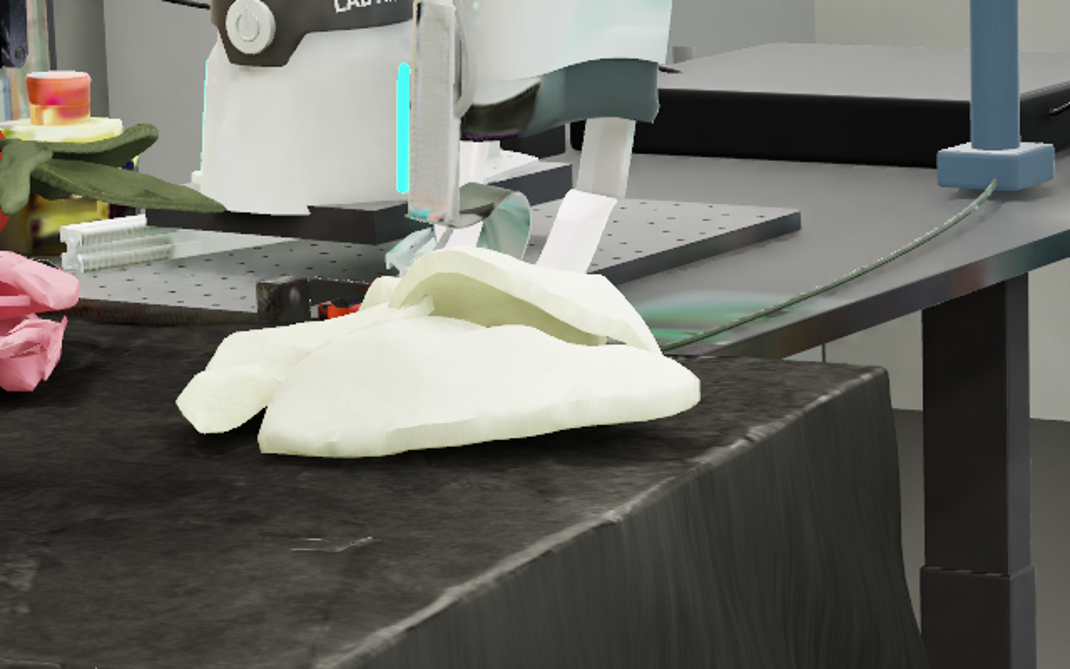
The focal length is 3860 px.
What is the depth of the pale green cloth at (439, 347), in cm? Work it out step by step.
Actual span: about 20.9 cm
Endpoints: (190, 381), (643, 320)
Apparent span = sqrt((643 - 190)^2 + (381 - 320)^2) = 457 px
Distance from the camera = focal length * actual span / apparent span = 3860 * 20.9 / 457 = 176.5 cm
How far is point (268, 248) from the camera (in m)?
2.381
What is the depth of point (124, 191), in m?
1.619
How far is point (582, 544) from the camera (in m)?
1.560
